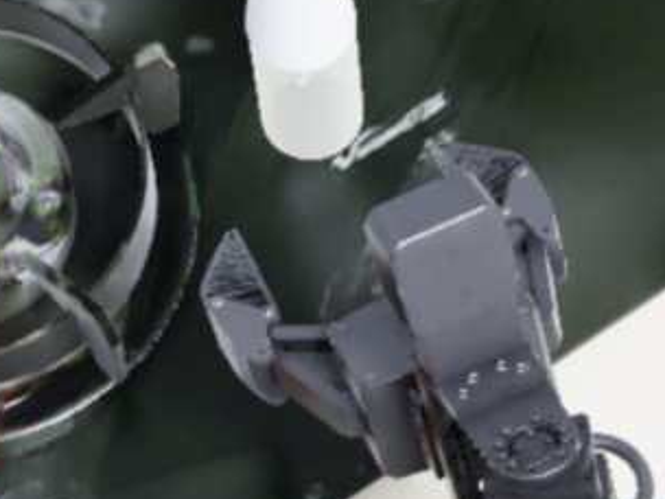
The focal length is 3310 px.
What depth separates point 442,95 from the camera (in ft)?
5.264

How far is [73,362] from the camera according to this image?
5.091ft

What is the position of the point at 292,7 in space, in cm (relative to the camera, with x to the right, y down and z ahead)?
(-1.8, -10.7, 146.1)

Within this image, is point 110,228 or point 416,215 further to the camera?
point 110,228

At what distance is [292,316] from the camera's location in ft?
5.117

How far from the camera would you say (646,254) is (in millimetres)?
1564

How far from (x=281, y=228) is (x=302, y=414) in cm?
9.6

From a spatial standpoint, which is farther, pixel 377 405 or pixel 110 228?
pixel 110 228

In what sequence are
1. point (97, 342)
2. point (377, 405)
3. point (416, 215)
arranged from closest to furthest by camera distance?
point (416, 215) < point (377, 405) < point (97, 342)

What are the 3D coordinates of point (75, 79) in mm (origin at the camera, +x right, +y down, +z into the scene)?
(-125, -83, 1615)

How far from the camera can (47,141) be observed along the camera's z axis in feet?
5.113

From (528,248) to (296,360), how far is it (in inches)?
4.27

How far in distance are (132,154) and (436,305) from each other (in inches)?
15.44

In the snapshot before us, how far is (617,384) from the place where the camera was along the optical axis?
5.064 ft

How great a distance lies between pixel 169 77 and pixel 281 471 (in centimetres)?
19.3

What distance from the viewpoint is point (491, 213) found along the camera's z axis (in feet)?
4.008

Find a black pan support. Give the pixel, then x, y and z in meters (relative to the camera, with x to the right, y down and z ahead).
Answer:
(143, 90), at (-0.089, -0.075, 1.556)

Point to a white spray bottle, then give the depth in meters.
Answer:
[307,125], 1.555 meters

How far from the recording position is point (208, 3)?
1632 millimetres
